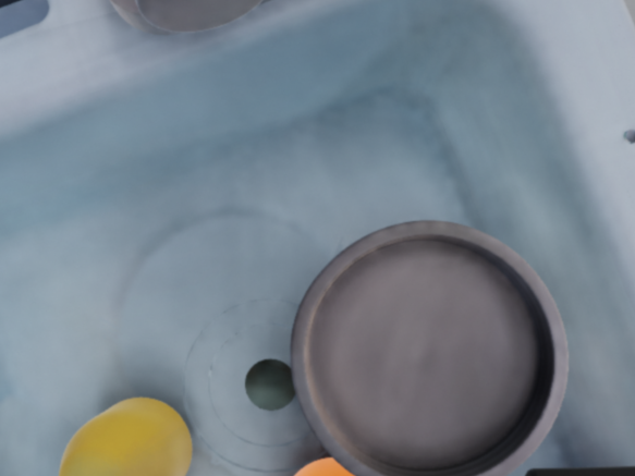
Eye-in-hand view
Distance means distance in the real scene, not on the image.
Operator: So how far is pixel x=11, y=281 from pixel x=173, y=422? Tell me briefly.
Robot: approx 7.6 cm
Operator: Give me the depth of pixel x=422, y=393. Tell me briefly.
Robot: About 13.3 cm from the camera.
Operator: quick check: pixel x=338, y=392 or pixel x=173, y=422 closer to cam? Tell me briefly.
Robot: The closer one is pixel x=338, y=392.
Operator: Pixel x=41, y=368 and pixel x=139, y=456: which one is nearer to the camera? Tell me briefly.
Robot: Pixel x=139, y=456 is closest.
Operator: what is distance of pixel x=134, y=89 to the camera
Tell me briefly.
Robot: Depth: 14.1 cm.
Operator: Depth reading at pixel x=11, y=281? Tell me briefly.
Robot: It's roughly 18.7 cm from the lens.
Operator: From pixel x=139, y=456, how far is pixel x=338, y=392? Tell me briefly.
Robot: It's about 6.5 cm.
